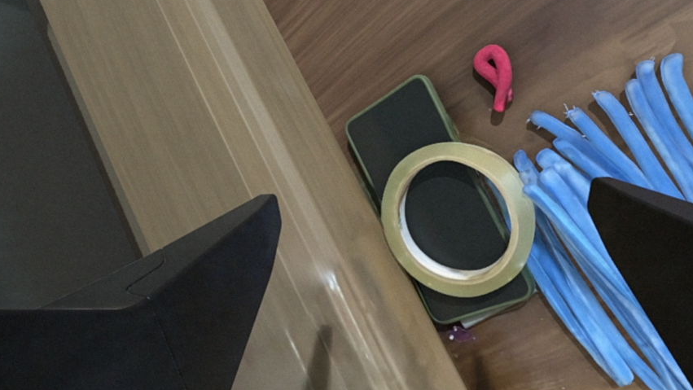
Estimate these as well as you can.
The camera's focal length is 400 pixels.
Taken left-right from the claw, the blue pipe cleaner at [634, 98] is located 125 mm right.
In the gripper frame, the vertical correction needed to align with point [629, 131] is 21 mm down.
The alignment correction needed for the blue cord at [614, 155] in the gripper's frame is 118 mm right and 35 mm down.
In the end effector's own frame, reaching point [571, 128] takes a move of 99 mm right, 25 mm down and 133 mm forward.
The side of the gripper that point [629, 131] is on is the right.
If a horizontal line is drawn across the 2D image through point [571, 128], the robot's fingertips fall below it.
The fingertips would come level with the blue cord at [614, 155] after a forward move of 113 mm.
